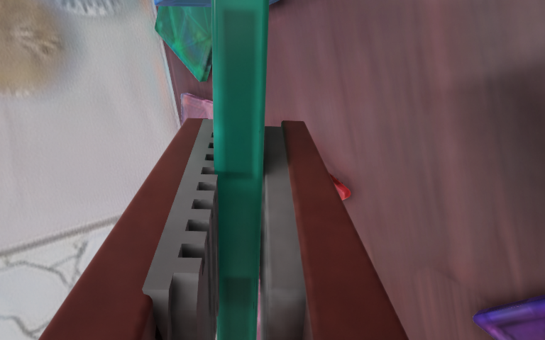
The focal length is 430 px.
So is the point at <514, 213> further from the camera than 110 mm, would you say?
Yes
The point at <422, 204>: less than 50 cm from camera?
Yes
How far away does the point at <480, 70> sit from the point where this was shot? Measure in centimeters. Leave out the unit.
18.4
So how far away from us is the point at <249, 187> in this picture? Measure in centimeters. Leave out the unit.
5.3
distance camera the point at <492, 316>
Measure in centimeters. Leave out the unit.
19.8
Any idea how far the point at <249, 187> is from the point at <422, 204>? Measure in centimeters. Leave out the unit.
18.4
